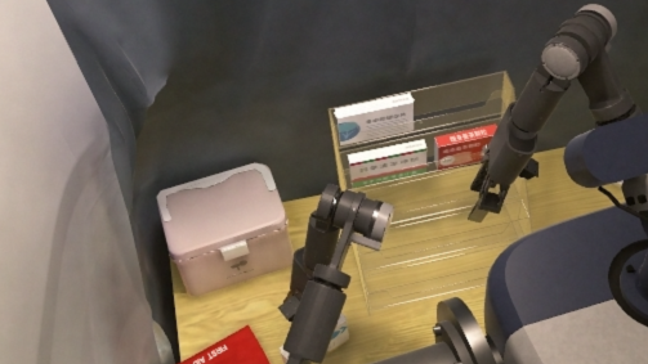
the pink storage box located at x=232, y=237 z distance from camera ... 1503 mm.
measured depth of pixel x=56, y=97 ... 1014 mm.
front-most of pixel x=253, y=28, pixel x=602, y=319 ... Pixel x=602, y=319.
